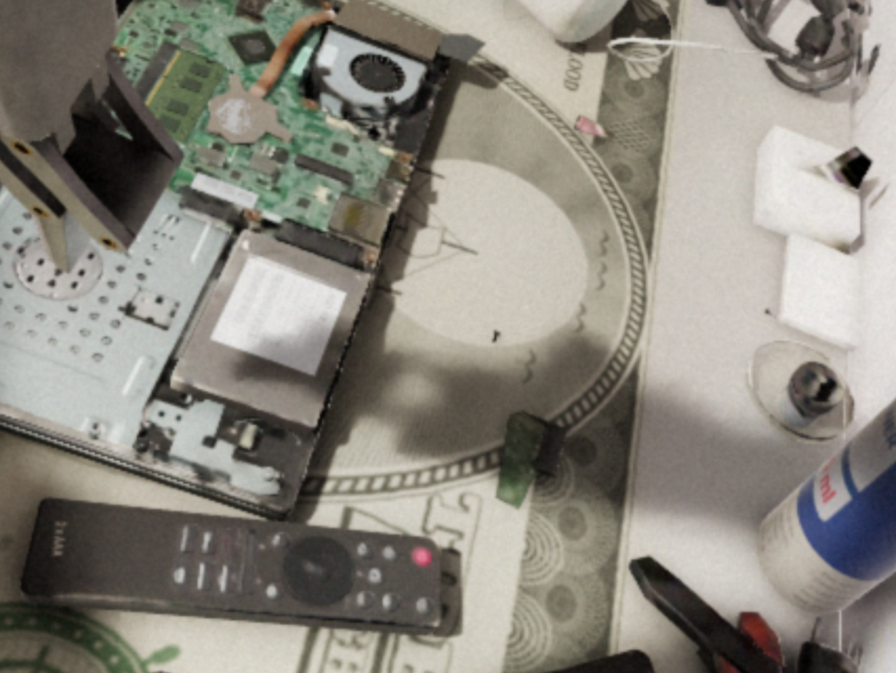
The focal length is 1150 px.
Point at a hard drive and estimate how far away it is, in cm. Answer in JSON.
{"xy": [280, 318], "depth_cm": 56.7}
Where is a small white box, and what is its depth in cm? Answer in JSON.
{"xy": [796, 171], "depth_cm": 75.8}
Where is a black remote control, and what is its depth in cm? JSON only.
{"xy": [190, 556], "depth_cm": 48.6}
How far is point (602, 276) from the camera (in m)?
0.682
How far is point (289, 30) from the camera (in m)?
0.699
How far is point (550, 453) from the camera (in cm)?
58.9
